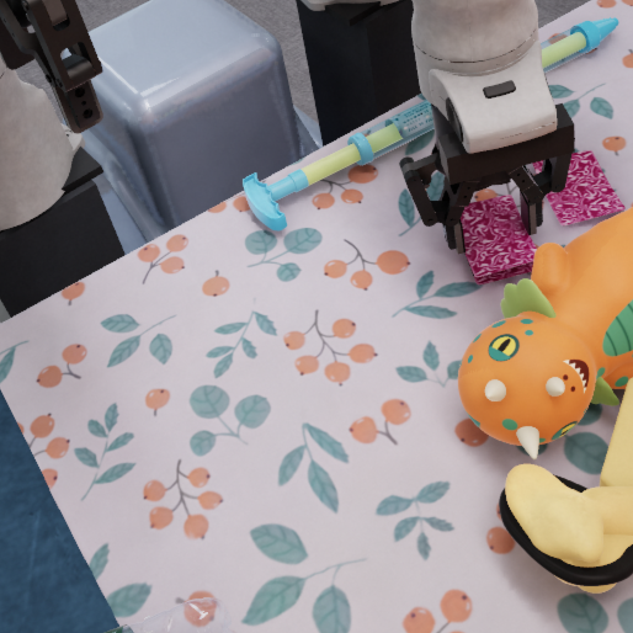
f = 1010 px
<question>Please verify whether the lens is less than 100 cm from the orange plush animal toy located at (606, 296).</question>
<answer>yes</answer>
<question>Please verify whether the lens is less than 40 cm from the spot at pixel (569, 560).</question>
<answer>no</answer>
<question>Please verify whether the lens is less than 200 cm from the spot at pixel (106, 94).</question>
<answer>yes</answer>
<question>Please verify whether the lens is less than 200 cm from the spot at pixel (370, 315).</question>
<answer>yes</answer>
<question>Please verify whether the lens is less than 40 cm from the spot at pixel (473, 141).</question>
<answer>no</answer>
